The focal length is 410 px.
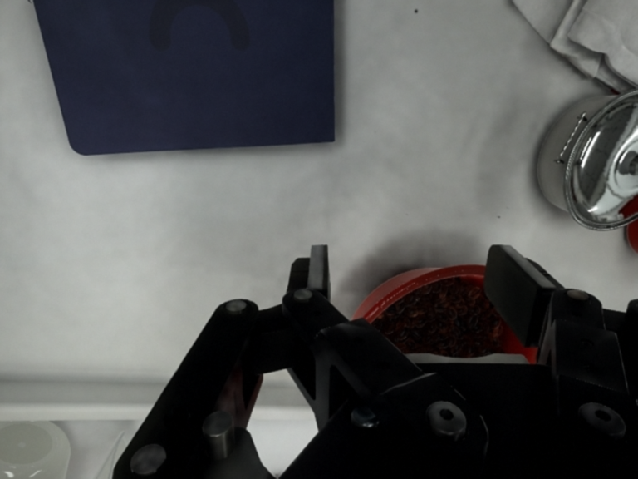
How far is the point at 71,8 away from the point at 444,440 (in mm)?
236

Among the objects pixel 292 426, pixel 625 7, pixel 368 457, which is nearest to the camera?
pixel 368 457

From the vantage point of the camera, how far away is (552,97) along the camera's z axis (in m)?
0.296

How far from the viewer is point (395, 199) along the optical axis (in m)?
0.295

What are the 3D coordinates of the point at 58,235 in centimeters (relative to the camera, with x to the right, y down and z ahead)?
(-15.8, -0.2, 24.8)

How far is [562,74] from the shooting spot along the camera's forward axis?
291 millimetres

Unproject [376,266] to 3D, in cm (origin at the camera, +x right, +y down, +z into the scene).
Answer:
(4.4, 2.1, 31.3)

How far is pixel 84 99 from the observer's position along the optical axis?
8.20 inches

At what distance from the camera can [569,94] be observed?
29.8cm

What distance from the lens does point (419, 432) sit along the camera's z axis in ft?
0.216

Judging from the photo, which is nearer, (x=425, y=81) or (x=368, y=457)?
(x=368, y=457)

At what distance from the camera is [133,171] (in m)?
0.245

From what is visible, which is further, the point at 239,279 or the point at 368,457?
the point at 239,279

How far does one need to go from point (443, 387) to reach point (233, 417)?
51 mm

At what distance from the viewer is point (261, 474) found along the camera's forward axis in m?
0.074

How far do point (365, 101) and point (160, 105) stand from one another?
125mm

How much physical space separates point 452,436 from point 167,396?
5.5cm

